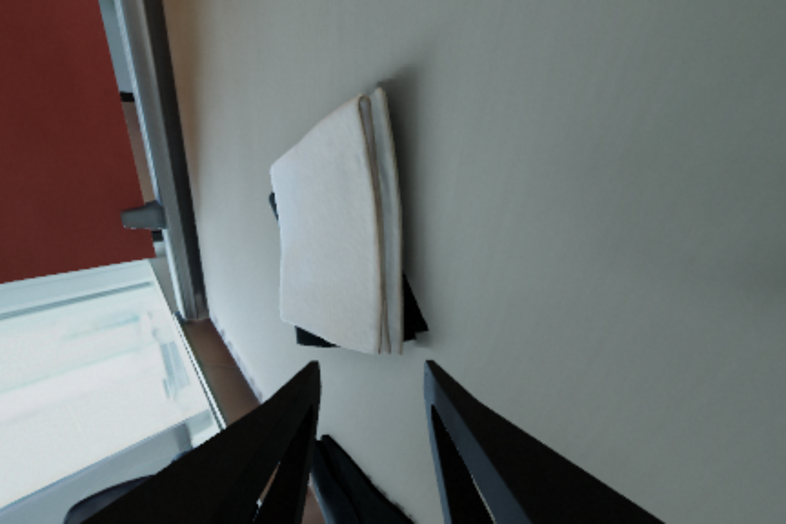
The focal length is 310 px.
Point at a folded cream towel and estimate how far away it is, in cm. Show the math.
Position in the image: (332, 202)
Edges: (331, 112), (346, 347)
Apparent size = √((346 - 331)² + (347 - 112)²) = 235 px
Real size ≈ 16.3 cm
Depth = focal length × real size / apparent size = 310 × 16.3 / 235 = 21.5 cm
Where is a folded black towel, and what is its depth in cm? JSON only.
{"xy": [412, 315], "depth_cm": 20.6}
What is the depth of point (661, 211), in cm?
10.4
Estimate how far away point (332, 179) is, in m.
0.206
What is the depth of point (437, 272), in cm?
18.3
